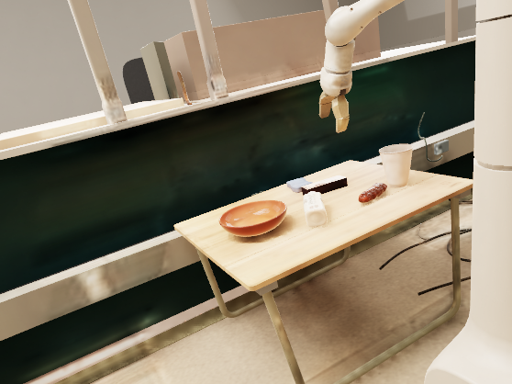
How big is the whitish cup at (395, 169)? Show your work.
Physical size ≈ 14.8 cm
Edge pixels: (395, 144), (395, 188)
Size in pixels = 188 − 144 = 44 px
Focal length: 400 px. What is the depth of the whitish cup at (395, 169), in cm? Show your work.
Distance from the camera = focal length × physical size ÷ size in pixels = 400 × 14.8 ÷ 44 = 134.5 cm
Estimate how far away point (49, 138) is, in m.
1.281
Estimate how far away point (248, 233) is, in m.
1.105
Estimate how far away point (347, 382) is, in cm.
116.1
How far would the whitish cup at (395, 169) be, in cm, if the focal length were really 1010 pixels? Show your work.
Distance from the camera = focal length × physical size ÷ size in pixels = 1010 × 14.8 ÷ 44 = 339.7 cm
